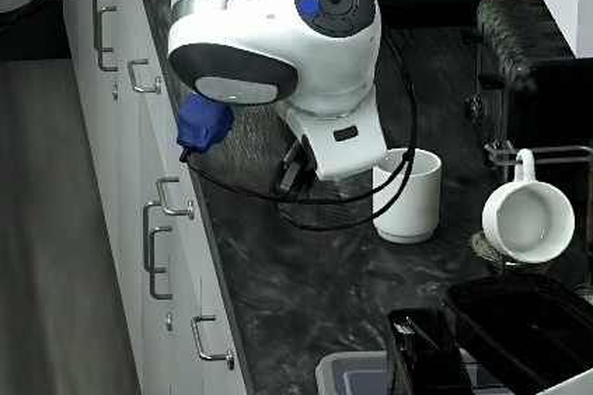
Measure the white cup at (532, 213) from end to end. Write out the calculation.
Real size ≈ 8.0 cm
Opposite edges: (506, 254), (551, 185)
Apparent size = √((551 − 506)² + (254 − 185)²) = 82 px
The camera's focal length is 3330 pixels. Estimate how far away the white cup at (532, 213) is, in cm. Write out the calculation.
Depth = focal length × real size / apparent size = 3330 × 8.0 / 82 = 324.9 cm
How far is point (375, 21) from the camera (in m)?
2.799
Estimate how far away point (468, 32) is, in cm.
405.7
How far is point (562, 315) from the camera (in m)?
3.330
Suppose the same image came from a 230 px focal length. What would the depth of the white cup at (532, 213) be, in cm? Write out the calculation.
Depth = focal length × real size / apparent size = 230 × 8.0 / 82 = 22.4 cm
